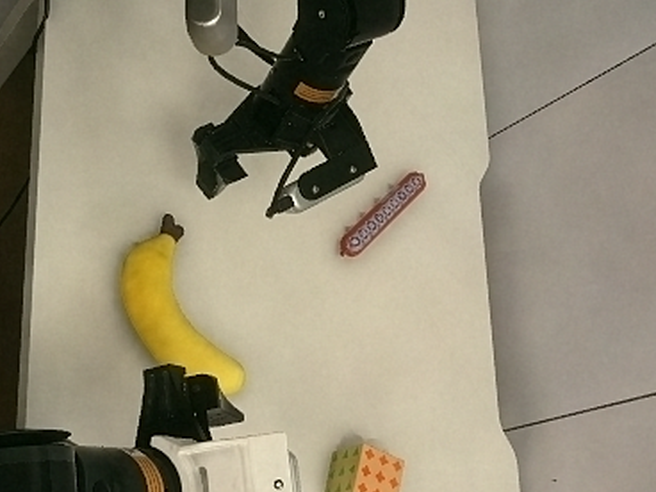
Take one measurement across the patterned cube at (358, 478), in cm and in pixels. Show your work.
Physical span ≈ 7.6 cm
Opposite edges: (328, 473), (398, 486)
Apparent span = sqrt((398 - 328)^2 + (486 - 473)^2) = 71 px
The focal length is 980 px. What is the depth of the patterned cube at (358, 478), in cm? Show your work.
Distance = focal length * physical span / apparent span = 980 * 7.6 / 71 = 104.9 cm
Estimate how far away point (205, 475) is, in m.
0.573
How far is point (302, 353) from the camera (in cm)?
105.2
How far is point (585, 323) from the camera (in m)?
1.164
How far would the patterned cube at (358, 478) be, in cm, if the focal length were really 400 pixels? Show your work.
Distance = focal length * physical span / apparent span = 400 * 7.6 / 71 = 42.8 cm
